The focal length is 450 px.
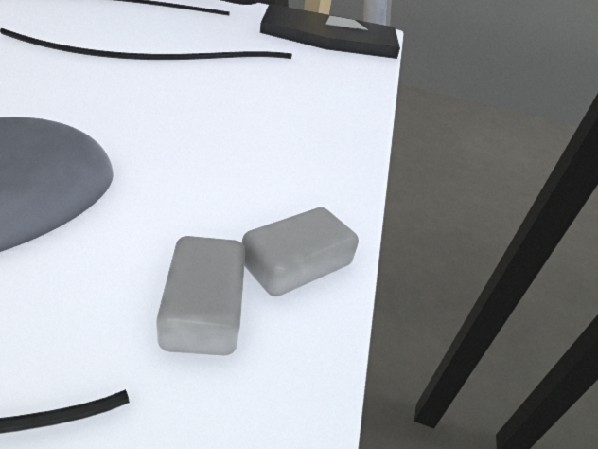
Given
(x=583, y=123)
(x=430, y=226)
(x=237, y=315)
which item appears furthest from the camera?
(x=430, y=226)

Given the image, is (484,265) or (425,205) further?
(425,205)

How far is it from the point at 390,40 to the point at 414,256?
38.65 inches

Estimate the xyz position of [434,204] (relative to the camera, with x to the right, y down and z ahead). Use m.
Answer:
(0.463, -0.069, 1.567)

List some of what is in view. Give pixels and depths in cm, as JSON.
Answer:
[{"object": "black angular block", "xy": [307, 21], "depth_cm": 42.5}, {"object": "cable", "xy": [133, 55], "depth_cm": 31.0}]

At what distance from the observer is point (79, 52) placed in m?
0.304

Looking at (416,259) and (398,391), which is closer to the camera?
(398,391)

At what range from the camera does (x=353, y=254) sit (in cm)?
17.1

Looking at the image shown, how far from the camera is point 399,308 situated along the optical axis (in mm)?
1150

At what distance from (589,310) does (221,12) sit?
127.0 centimetres

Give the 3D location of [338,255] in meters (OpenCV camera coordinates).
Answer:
(0.014, 0.011, 0.164)

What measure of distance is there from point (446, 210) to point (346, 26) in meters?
1.219

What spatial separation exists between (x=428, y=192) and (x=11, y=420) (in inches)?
63.41

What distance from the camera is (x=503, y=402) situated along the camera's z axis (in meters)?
0.982

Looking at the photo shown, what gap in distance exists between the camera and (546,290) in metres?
1.298

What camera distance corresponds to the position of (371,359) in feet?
3.319

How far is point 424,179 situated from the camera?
5.550 feet

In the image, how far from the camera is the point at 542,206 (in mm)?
595
